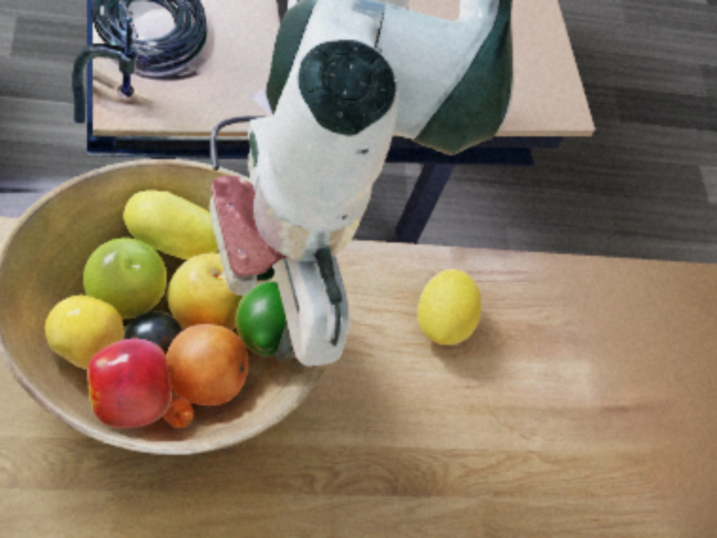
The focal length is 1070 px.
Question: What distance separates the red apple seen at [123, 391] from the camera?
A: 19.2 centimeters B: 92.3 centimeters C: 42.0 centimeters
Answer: B

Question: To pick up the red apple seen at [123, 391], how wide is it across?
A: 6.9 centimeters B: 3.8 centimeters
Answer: A

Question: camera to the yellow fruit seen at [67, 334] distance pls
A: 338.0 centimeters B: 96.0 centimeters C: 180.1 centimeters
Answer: B

